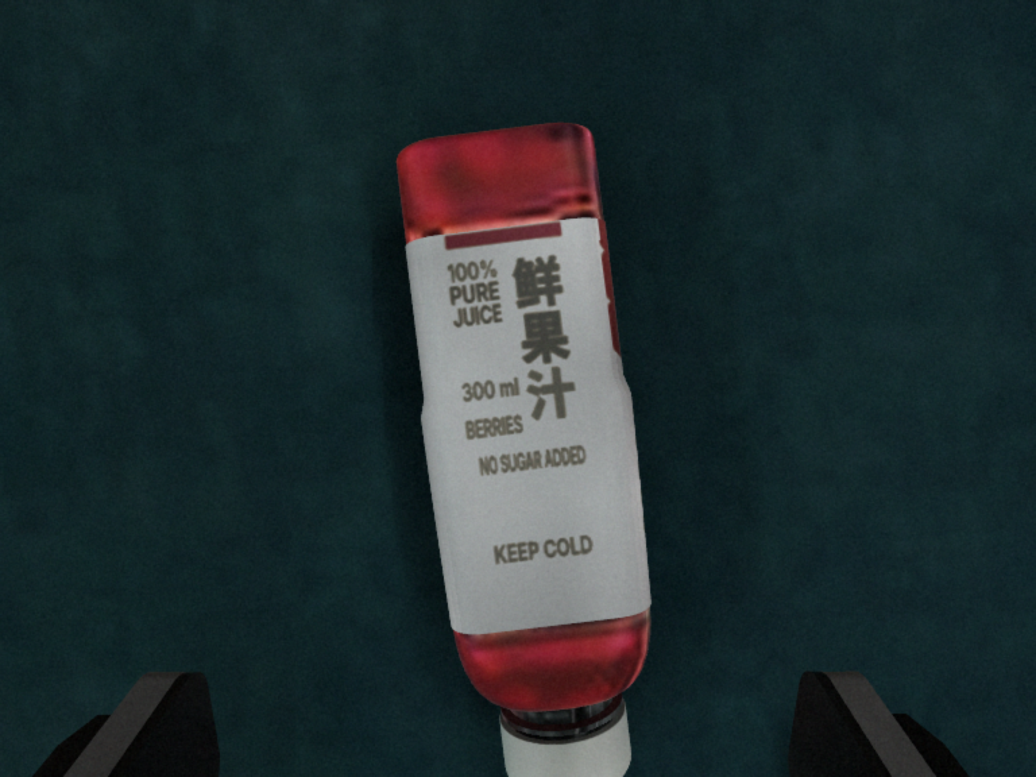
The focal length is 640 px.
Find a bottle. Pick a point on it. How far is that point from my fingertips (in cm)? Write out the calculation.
Where the fingertips would meet: at (504, 690), depth ≈ 10.0 cm
Bottle: at (561, 657), depth ≈ 17.3 cm
Ahead = object depth − fingertip depth = 17.3 − 10.0 = 7.3 cm
Right of the fingertips ≈ 1.4 cm
Down from the fingertips ≈ 2.5 cm
Distance = √(ahead² + right² + down²) = √(7.3² + 1.4² + 2.5²) = 7.8 cm
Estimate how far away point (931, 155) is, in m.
0.23
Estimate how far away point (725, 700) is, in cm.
23.0
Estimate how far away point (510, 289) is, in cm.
17.2
